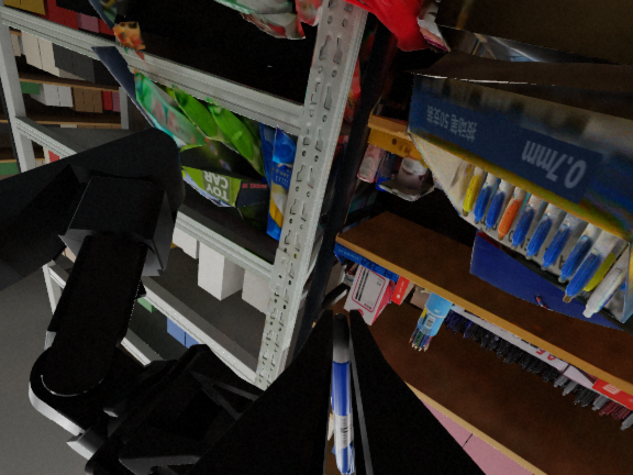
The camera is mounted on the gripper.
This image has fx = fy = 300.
The approach-axis offset between the TCP and the white pen near (620, 274) is 7.6 centimetres.
To reach the white pen near (620, 274), the hand has to go right.
